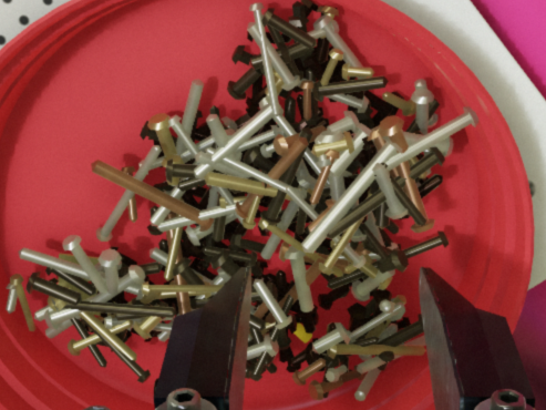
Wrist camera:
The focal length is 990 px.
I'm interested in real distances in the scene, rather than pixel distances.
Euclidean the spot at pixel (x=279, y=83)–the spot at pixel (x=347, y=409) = 90 millimeters
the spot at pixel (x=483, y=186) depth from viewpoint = 233 millimeters
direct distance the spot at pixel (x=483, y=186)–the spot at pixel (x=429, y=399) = 54 millimeters
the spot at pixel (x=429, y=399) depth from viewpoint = 242 millimeters
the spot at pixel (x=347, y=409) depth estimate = 257 millimeters
